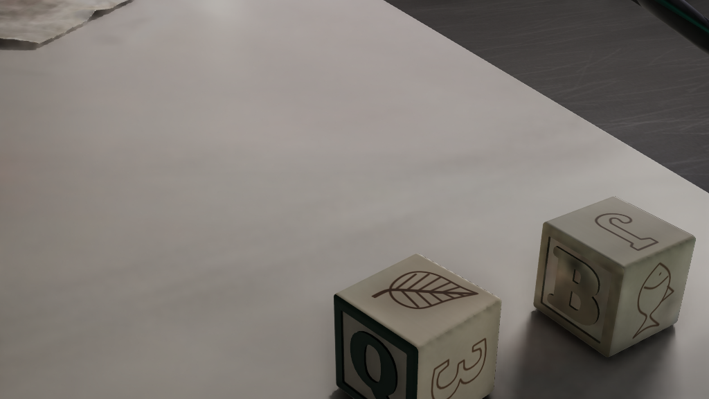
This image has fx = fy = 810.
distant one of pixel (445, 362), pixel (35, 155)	pixel (35, 155)
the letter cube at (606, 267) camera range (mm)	216
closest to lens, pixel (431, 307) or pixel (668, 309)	pixel (431, 307)
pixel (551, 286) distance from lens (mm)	239
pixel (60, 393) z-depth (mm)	217
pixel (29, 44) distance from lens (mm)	495
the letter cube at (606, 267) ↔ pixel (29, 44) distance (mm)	401
